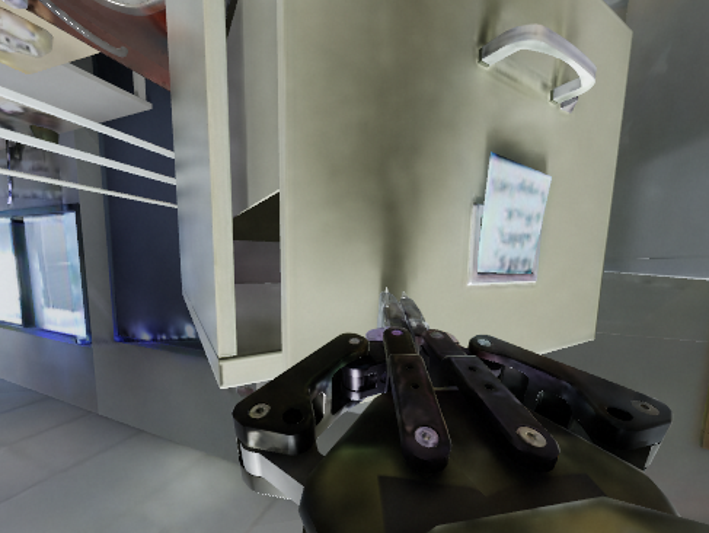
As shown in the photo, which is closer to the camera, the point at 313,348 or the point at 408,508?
the point at 408,508

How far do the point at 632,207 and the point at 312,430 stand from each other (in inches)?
30.56

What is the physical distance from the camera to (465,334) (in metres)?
0.212

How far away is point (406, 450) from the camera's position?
6.5 centimetres

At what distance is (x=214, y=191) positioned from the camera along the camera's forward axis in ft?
0.761

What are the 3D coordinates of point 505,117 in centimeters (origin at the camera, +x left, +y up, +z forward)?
(-10.3, 10.0, 22.5)

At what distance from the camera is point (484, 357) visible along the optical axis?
116mm

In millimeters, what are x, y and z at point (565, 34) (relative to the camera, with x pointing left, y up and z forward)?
(-161, 175, 261)

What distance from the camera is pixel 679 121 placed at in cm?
50.4

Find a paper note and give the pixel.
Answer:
(502, 211)

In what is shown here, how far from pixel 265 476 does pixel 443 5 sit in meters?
0.244

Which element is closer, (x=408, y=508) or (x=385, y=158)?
(x=408, y=508)

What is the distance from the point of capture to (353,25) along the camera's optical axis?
0.158 meters

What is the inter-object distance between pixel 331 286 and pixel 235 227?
2.184 ft

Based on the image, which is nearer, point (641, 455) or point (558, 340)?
point (641, 455)

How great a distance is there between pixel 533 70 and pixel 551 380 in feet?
0.768

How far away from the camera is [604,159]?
1.026 feet

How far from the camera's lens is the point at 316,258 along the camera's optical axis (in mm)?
149
